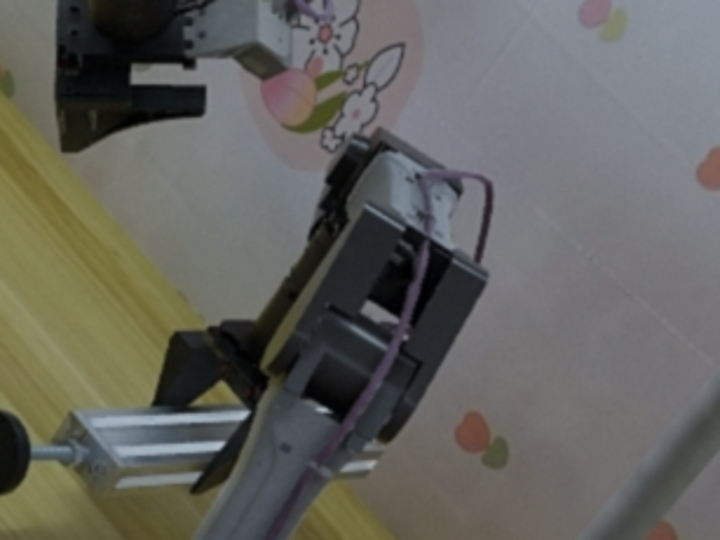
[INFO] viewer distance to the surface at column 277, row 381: 1.94 metres
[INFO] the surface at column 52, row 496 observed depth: 2.27 metres
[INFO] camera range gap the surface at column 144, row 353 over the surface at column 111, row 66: 0.37 metres
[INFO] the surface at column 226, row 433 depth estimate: 2.25 metres
